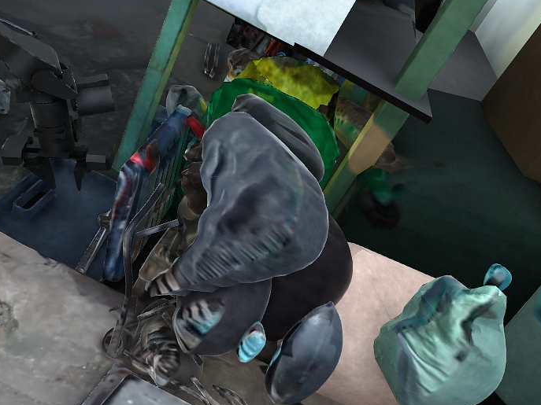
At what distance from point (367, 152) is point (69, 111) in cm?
75.7

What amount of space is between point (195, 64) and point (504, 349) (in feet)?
4.629

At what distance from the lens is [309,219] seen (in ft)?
2.264

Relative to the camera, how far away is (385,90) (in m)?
1.040

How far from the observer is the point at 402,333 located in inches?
31.95

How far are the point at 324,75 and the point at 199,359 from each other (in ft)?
2.660

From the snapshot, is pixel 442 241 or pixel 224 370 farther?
pixel 442 241

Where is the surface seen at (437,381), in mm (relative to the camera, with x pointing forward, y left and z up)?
(802, -248, -267)

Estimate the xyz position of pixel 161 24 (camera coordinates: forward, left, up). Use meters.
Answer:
(2.035, 0.403, 0.660)

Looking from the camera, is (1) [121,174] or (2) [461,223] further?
(2) [461,223]

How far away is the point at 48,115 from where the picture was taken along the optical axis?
89.8 centimetres

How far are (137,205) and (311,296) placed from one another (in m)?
0.306

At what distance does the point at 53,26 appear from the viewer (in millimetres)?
1664

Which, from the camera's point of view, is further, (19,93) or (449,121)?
(449,121)

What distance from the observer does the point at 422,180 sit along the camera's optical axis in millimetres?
1141

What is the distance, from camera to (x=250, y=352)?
756 mm

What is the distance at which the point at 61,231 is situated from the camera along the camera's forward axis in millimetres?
1058
